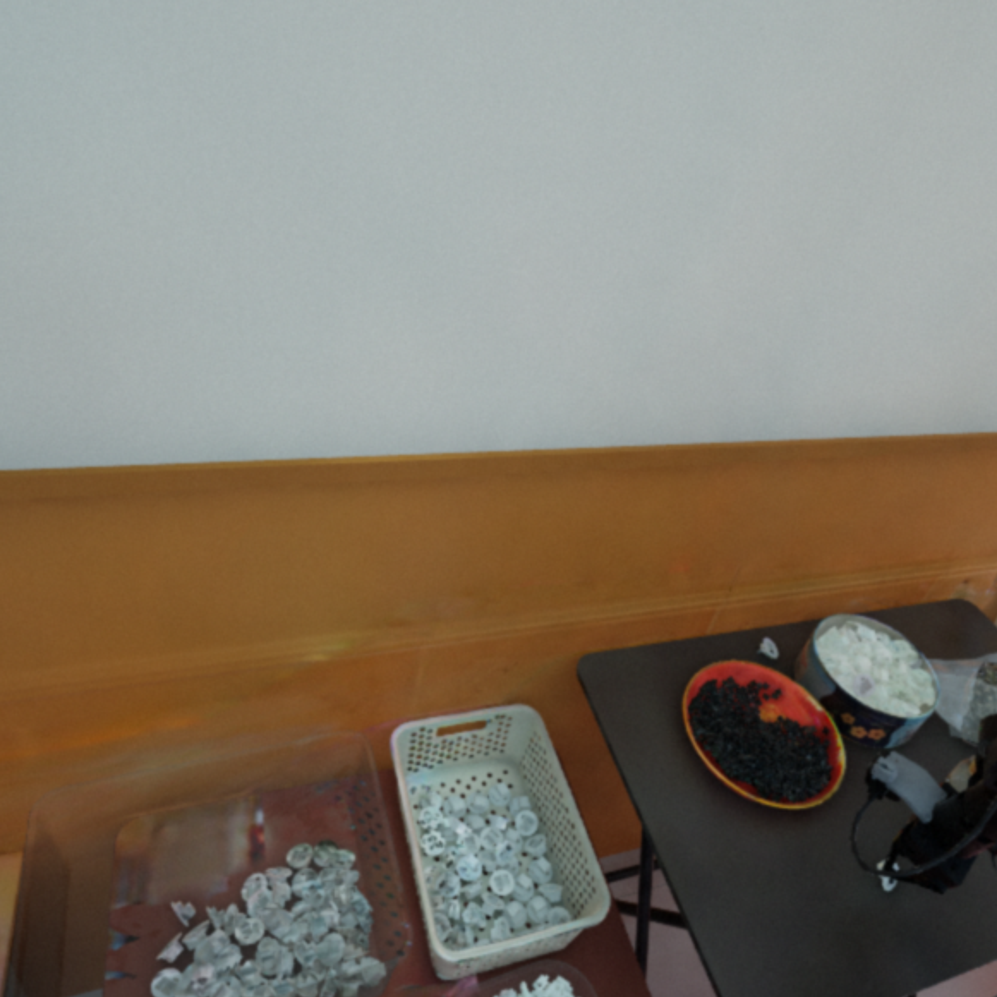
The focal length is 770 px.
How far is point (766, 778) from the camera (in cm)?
99.1
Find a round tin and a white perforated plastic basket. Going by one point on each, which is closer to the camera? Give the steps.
Round tin: at (891, 735), depth ≈ 107.4 cm
White perforated plastic basket: at (592, 908), depth ≈ 96.7 cm
Comparison: 96.7 < 107.4
Answer: white perforated plastic basket
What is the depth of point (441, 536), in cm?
88.7
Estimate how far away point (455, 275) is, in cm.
68.7
